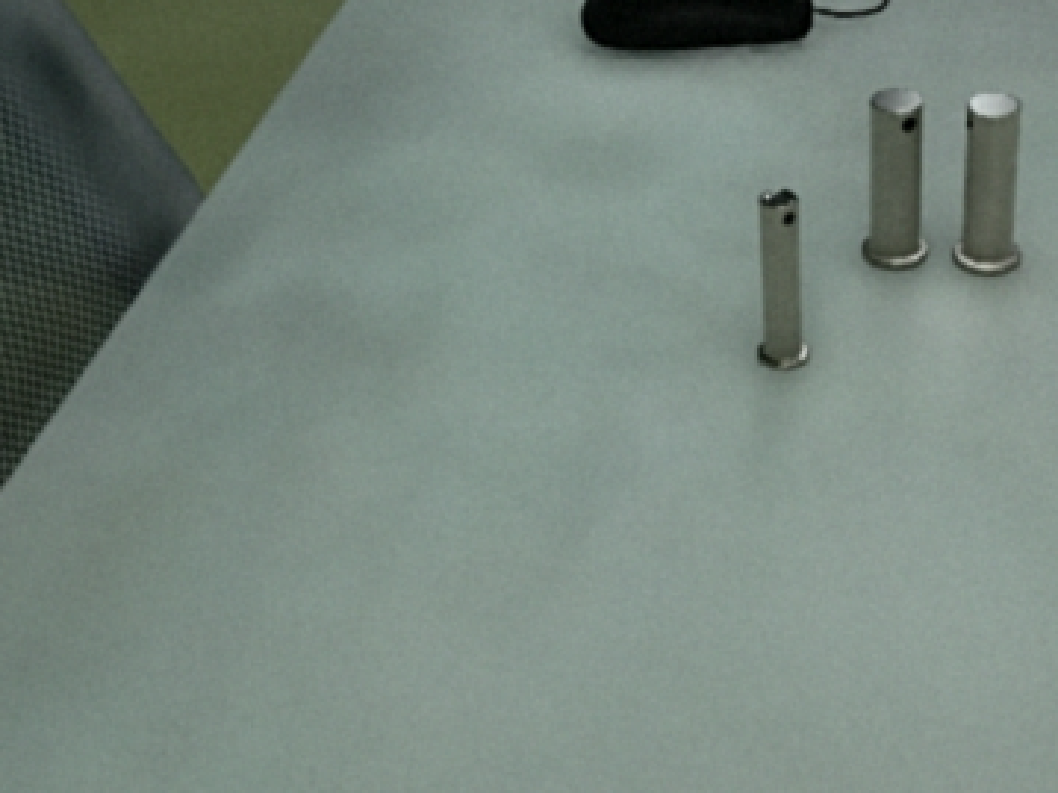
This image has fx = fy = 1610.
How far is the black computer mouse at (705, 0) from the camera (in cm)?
76.6
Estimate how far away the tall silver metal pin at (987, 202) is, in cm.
59.3
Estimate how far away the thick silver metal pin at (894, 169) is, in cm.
59.3
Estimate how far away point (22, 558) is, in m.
0.483
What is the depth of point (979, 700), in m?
0.420
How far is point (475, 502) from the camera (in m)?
0.495
